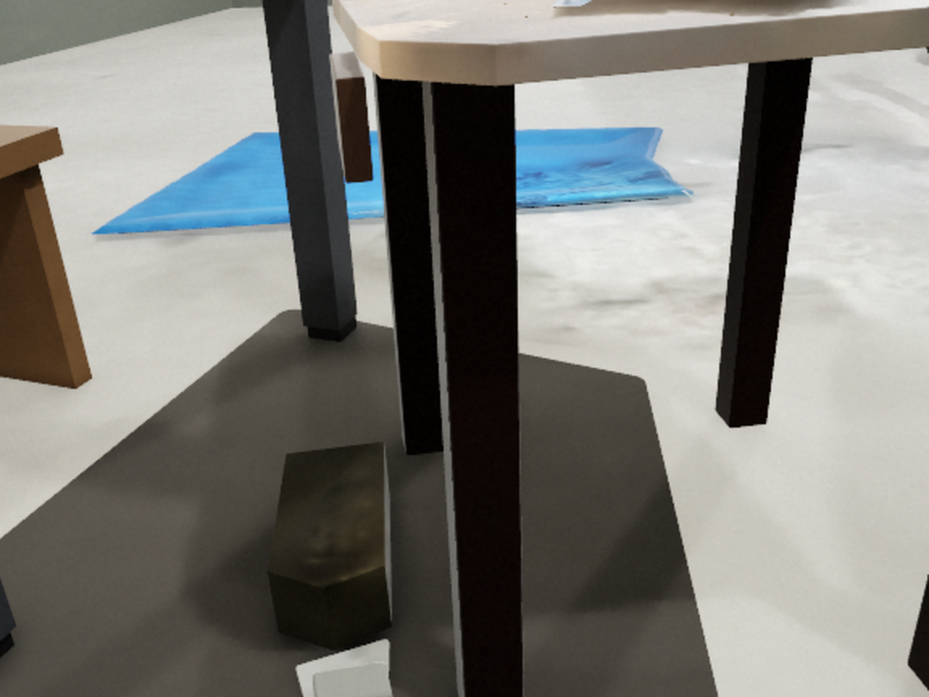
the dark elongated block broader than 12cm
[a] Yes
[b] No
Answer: b
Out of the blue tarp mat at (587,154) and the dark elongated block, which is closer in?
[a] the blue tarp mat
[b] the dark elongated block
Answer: b
